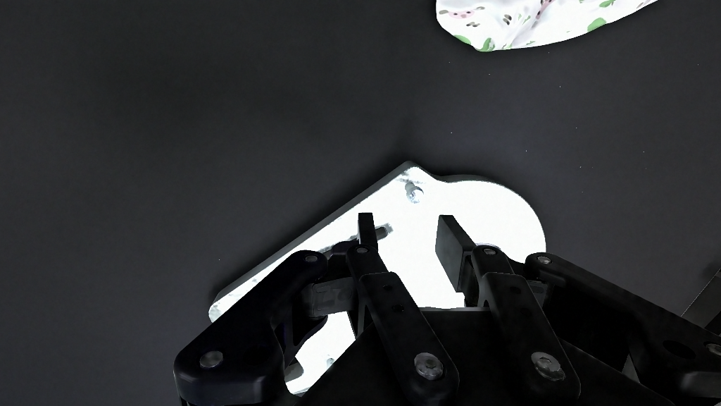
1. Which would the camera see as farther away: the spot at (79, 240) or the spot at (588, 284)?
spot at (79, 240)
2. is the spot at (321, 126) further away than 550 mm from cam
nope
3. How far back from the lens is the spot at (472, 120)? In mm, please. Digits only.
256
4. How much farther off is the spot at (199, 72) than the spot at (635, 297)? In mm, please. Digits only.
135
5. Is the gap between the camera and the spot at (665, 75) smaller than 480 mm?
yep
